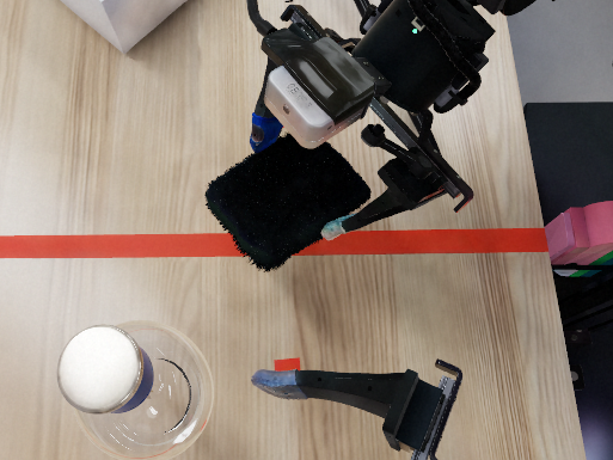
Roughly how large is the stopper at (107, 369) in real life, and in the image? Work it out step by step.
Real size ≈ 4.7 cm
Opposite edges: (71, 405), (136, 341)
Apparent size = sqrt((136 - 71)^2 + (405 - 341)^2) = 91 px
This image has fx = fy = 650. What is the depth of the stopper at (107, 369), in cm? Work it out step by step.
Distance from the camera = focal length * real size / apparent size = 650 * 4.7 / 91 = 33.6 cm
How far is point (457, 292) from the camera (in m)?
0.510
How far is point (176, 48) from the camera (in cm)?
60.8
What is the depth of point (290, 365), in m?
0.499
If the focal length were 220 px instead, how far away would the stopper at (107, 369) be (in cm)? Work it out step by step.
Distance from the camera = focal length * real size / apparent size = 220 * 4.7 / 91 = 11.4 cm
